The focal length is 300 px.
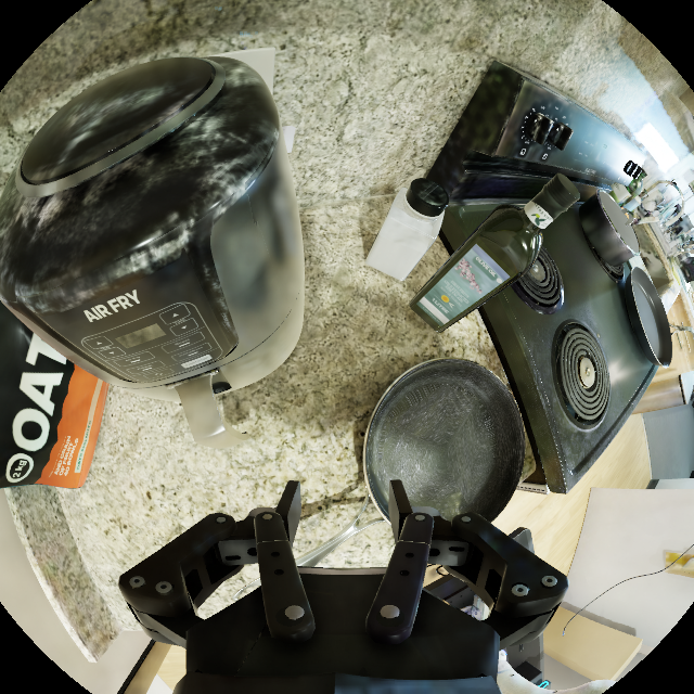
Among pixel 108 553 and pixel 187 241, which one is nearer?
pixel 187 241

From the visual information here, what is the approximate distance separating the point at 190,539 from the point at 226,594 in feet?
1.229

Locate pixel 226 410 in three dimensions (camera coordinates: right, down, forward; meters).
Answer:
(-0.164, 0.086, 0.374)

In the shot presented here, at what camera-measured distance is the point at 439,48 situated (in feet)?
0.742

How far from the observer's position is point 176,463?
339 mm

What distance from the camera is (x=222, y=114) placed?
0.369 ft

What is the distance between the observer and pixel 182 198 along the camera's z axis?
97mm

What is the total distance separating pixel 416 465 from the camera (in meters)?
0.400

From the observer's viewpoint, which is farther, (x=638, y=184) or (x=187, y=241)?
(x=638, y=184)

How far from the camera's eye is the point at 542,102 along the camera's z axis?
258mm

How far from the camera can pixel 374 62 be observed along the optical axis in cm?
24.0

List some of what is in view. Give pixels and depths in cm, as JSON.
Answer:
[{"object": "pot", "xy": [602, 225], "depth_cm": 52.1}, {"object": "dark green oil bottle", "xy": [457, 285], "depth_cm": 35.5}, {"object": "pan", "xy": [653, 335], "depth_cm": 56.9}, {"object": "small white container", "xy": [390, 251], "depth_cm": 41.7}, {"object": "air fryer", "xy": [201, 415], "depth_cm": 21.7}]

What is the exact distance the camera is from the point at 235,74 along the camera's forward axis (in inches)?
5.04

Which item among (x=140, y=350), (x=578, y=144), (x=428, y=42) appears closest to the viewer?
(x=140, y=350)

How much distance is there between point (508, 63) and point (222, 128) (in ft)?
1.507

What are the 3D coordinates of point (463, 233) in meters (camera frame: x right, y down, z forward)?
(0.205, -0.199, 0.469)

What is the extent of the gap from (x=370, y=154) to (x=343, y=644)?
1.737 ft

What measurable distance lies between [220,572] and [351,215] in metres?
0.531
